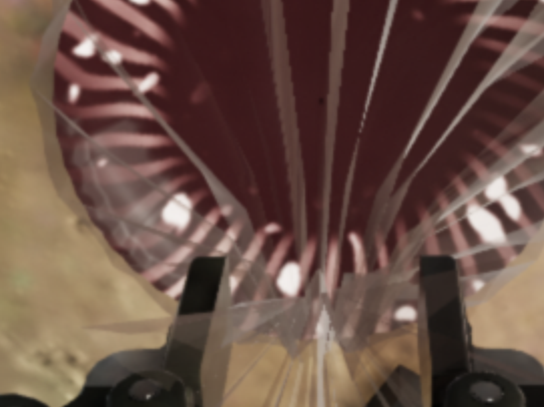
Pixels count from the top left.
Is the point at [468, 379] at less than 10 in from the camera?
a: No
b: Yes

b

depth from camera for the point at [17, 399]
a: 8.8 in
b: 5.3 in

b

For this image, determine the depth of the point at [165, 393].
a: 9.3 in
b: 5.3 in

b

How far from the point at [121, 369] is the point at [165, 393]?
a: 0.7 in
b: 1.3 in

a

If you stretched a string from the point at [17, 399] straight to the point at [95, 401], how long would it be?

0.5 in

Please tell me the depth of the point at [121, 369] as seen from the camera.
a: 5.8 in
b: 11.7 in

a

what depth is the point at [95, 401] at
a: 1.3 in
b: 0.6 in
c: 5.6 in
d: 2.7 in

c

